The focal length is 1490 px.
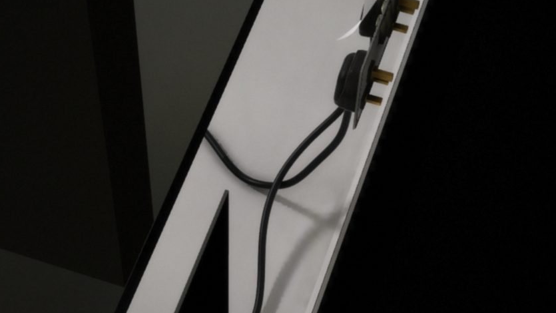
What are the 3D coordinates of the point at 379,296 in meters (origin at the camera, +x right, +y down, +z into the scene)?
(0.160, 0.222, 2.370)

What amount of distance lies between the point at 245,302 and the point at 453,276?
1.089 metres

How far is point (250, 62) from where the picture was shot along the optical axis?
1497 millimetres

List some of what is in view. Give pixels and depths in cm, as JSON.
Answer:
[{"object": "black power cord", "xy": [339, 136], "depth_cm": 131.9}]

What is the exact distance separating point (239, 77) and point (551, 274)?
1064 millimetres

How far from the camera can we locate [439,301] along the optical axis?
93.24 inches

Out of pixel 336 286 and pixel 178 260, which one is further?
pixel 336 286

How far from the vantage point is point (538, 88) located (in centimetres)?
259.8

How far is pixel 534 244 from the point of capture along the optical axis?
2429 mm

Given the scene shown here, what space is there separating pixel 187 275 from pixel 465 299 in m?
1.083

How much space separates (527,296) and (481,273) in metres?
0.082

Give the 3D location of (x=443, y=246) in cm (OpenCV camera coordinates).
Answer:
(26.8, 14.6, 242.2)

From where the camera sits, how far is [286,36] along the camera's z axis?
1.516m

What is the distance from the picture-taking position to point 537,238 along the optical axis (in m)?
2.436

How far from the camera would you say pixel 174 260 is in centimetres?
137.3

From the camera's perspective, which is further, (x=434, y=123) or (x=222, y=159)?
(x=434, y=123)

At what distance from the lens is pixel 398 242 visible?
7.953 feet
